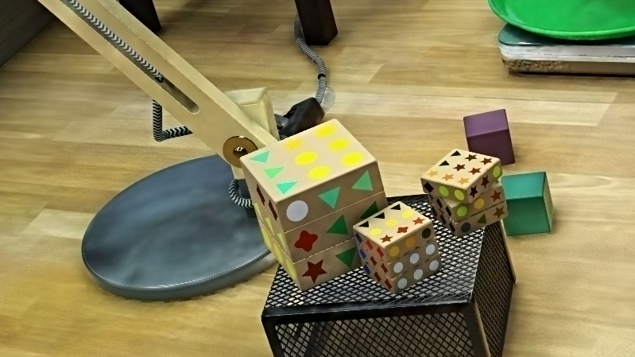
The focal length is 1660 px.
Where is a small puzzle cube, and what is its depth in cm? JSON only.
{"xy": [388, 235], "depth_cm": 80.5}
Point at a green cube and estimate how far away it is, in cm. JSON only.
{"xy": [521, 209], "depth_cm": 93.0}
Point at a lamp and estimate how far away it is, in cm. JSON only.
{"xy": [133, 235], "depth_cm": 101.8}
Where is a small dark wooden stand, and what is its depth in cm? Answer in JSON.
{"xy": [310, 1], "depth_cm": 118.4}
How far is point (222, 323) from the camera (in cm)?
93.9
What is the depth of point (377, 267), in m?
0.816
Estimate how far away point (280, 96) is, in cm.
115.4
